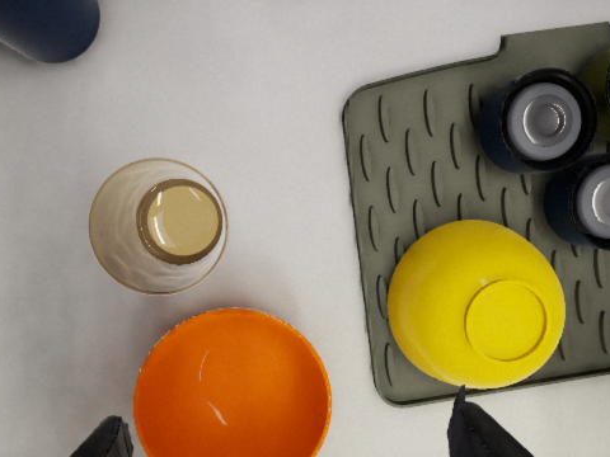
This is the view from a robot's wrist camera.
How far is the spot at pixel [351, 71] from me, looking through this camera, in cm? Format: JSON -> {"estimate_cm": 32.2}
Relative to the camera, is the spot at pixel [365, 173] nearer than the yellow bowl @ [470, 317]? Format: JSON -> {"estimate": false}
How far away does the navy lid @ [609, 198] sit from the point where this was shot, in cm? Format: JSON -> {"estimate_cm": 30.8}
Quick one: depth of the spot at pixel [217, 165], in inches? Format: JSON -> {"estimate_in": 12.5}
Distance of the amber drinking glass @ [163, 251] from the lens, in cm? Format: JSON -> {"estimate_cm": 31.0}
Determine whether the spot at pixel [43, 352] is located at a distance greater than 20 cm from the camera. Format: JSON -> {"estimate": true}
